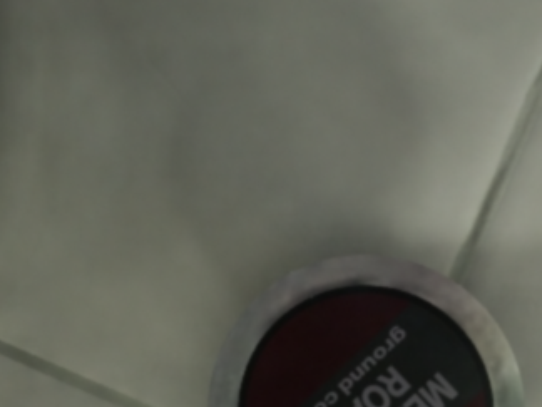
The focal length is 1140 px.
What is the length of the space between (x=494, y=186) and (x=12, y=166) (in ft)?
0.311

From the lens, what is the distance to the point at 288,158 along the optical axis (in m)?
0.226

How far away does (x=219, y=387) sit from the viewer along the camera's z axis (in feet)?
0.587

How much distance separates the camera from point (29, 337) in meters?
0.230

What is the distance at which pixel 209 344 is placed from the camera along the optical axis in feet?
0.738

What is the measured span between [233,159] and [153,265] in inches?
1.03

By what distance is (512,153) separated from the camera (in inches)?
8.69

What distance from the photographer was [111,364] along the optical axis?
0.227m

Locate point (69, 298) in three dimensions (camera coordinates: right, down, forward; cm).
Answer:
(-3.9, 1.9, 22.9)

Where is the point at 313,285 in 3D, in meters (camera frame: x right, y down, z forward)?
(0.007, 0.013, 0.178)

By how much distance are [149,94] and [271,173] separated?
1.12 inches

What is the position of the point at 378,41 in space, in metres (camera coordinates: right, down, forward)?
(0.021, -0.032, 0.225)

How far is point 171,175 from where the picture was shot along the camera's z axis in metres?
0.228

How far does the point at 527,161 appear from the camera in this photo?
0.722 feet

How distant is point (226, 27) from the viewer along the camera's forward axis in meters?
0.229
